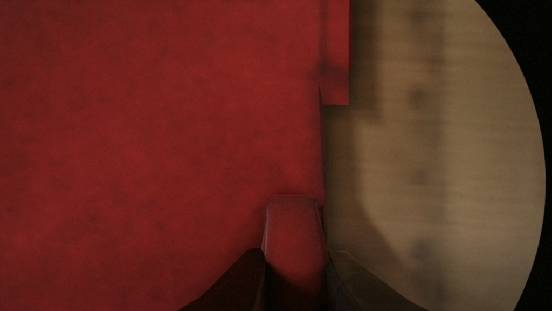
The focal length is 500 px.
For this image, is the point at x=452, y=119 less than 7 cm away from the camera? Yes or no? no
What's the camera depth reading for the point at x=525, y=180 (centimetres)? 12.0
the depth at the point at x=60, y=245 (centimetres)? 10.9
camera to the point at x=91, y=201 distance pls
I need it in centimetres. 10.9
